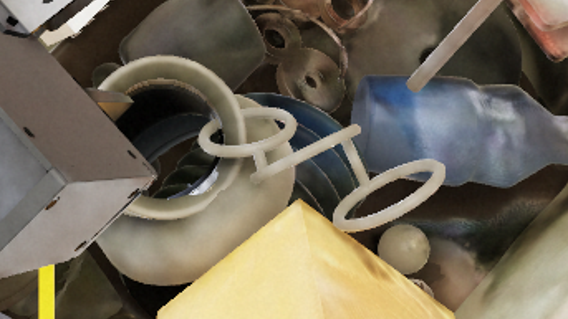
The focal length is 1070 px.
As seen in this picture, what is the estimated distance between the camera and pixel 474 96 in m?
0.639

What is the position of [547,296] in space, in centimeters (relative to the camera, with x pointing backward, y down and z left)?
(-58.8, 7.5, -14.3)

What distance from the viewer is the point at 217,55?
0.626 m

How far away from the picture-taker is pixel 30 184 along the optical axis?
0.288 m

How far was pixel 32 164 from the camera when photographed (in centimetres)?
28.7

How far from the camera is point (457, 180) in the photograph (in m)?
0.652

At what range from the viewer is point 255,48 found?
0.639 metres

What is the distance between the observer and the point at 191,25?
0.623 metres

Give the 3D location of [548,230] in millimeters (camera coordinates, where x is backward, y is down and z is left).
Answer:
(-673, 44, -164)

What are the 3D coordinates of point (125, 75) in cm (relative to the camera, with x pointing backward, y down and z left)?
(-53.0, -4.2, 8.0)

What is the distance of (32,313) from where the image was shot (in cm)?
61.7

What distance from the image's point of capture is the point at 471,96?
63.9cm
